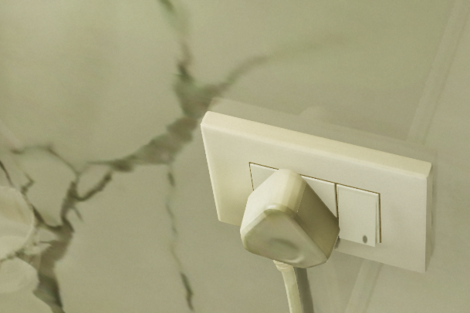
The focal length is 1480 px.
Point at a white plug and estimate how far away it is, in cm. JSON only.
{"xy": [281, 225], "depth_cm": 73.6}
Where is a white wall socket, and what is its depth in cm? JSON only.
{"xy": [374, 225], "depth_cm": 74.4}
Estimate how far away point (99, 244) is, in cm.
90.6
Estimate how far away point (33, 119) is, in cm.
81.0
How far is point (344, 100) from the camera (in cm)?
68.9
